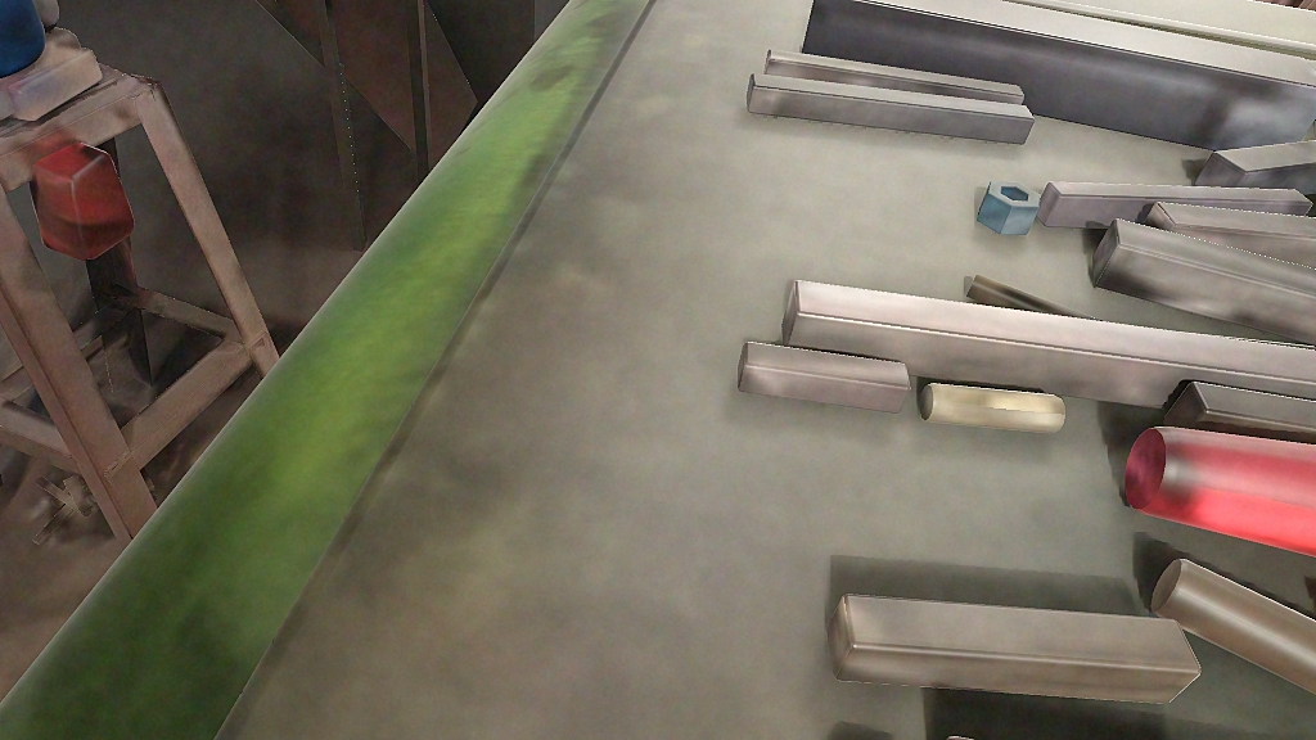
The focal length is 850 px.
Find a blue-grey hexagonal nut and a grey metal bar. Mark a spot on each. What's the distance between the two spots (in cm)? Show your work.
Blue-grey hexagonal nut: pixel (996, 213), depth ~ 17.2 cm
Grey metal bar: pixel (1144, 255), depth ~ 15.6 cm
Difference across the image ~ 2.3 cm
Depth difference = 17.2 - 15.6 = 1.6 cm
Distance = sqrt(difference across the image**2 + depth difference**2) = sqrt(2.3**2 + 1.6**2) = 2.8 cm
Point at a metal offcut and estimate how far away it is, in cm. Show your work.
Position in the image: (901, 657)
Edges: (827, 636), (1197, 662)
Size in pixels = sqrt((1197 - 827)**2 + (662 - 636)**2) = 371 px
Actual size ~ 4.1 cm
Distance = focal length * actual size / size in pixels = 850 * 4.1 / 371 = 9.4 cm
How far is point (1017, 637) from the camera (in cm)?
9.4
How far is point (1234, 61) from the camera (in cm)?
20.8
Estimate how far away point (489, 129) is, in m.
0.216
